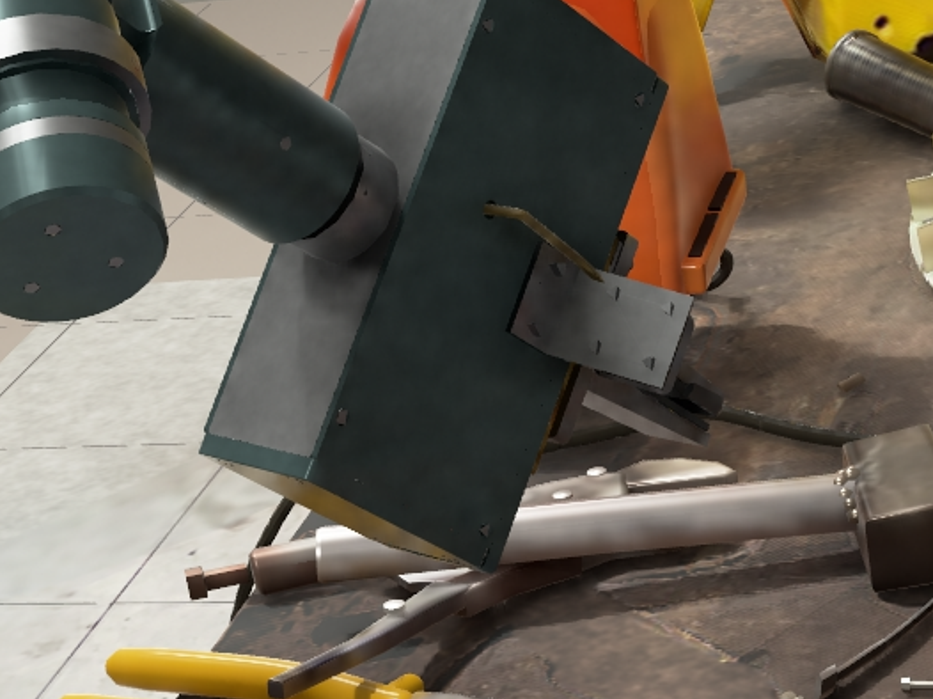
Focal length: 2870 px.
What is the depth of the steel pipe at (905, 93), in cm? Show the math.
True size ≈ 3.4 cm
Edge pixels: (894, 122), (919, 58)
Apparent size = √((919 - 894)² + (122 - 58)²) = 69 px
Depth = focal length · true size / apparent size = 2870 · 3.4 / 69 = 141.4 cm
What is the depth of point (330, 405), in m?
0.744
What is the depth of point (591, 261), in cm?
80.6
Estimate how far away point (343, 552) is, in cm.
99.7
